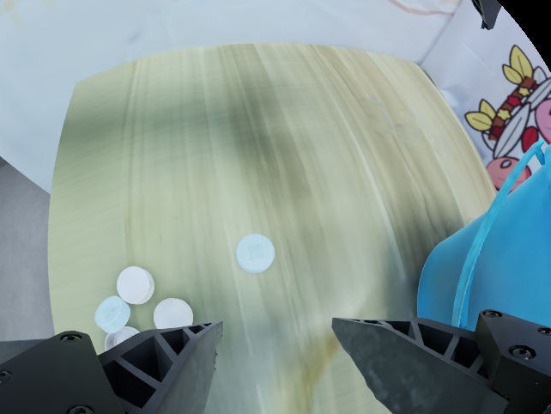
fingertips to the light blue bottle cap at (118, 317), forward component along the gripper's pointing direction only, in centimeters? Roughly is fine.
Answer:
7 centimeters.
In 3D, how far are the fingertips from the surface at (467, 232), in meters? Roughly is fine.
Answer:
0.20 meters.
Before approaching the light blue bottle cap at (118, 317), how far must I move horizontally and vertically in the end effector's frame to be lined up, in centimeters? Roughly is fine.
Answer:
Left: 12 centimeters / down: 3 centimeters.
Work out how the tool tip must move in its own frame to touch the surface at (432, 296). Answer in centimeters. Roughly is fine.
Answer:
Right: 16 centimeters / down: 2 centimeters / forward: 8 centimeters.
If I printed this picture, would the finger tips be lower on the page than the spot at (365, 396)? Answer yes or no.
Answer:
No.
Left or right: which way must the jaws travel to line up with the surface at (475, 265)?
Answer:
Right.
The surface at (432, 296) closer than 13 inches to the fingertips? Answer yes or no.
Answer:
Yes.
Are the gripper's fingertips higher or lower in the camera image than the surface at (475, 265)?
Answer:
Lower.
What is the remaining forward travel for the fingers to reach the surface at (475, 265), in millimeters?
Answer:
14 millimeters.
